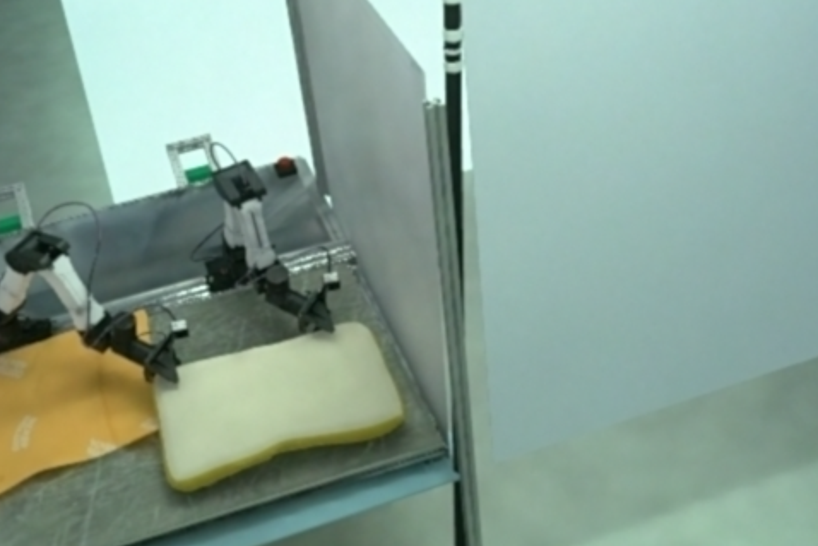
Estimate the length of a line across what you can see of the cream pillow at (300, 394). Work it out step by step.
True size ~ 52.3 cm
Opposite edges: (159, 436), (388, 369)
Size in the image = sqrt((388 - 159)**2 + (436 - 369)**2) = 239 px
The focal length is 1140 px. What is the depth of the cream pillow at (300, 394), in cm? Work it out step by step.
Depth = focal length * true size / size in the image = 1140 * 52.3 / 239 = 249.5 cm
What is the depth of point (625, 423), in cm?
347.8
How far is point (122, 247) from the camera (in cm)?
319.1
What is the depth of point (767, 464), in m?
3.29
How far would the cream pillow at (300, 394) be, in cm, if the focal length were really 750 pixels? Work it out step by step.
Depth = focal length * true size / size in the image = 750 * 52.3 / 239 = 164.1 cm
